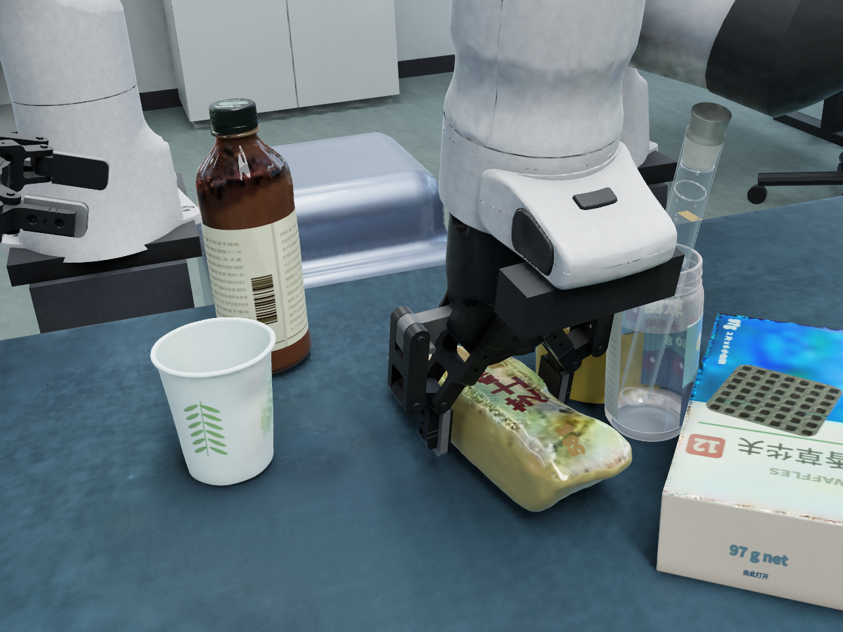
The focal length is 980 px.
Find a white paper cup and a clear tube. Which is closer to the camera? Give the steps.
White paper cup: pixel (232, 441), depth ≈ 57.9 cm
Clear tube: pixel (694, 182), depth ≈ 52.2 cm
Comparison: 52.2 < 57.9
Closer to the camera: clear tube
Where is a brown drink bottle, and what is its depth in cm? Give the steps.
Position in the image: (257, 205)
Opposite edges: (206, 256), (300, 244)
Apparent size = √((300 − 206)² + (256 − 244)²) = 95 px
Actual size ≈ 6.5 cm
Depth = focal length × actual size ÷ apparent size = 980 × 6.5 ÷ 95 = 67.1 cm
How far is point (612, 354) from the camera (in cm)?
60.0
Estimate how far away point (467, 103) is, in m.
0.457
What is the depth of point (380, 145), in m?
1.106
